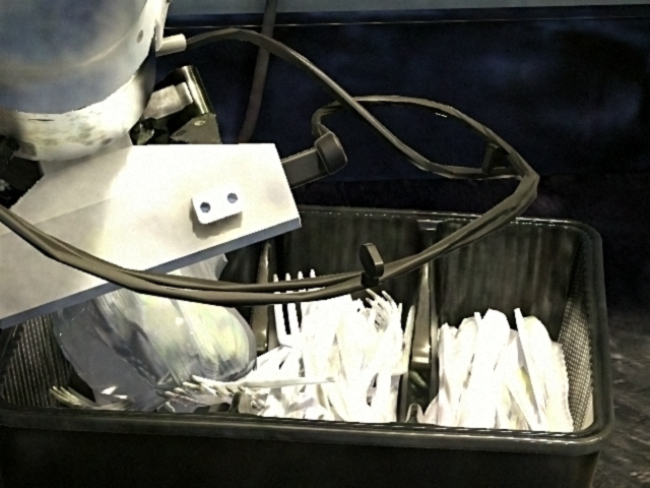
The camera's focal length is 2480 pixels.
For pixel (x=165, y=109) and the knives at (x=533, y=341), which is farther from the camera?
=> The knives at (x=533, y=341) are further.
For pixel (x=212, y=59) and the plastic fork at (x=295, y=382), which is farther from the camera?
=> Pixel (x=212, y=59) is further.
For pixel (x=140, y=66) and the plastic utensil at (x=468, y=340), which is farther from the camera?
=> The plastic utensil at (x=468, y=340) is further.
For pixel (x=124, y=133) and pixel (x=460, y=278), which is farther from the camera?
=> Pixel (x=460, y=278) is further.
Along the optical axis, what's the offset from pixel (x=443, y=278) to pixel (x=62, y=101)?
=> Approximately -0.37 m.
